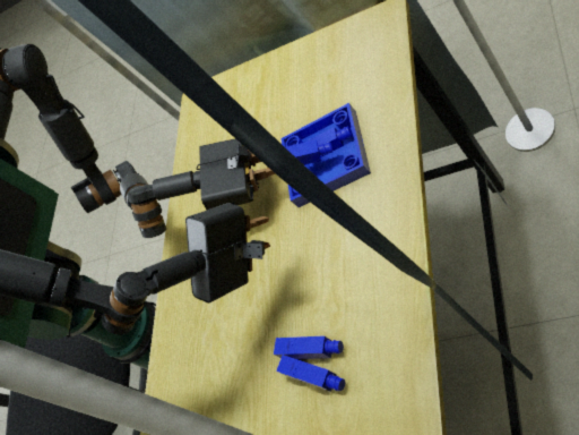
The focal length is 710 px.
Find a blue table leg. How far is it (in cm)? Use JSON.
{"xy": [313, 346], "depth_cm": 118.7}
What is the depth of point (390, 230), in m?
1.242
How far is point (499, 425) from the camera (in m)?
1.729
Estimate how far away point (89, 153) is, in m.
1.573
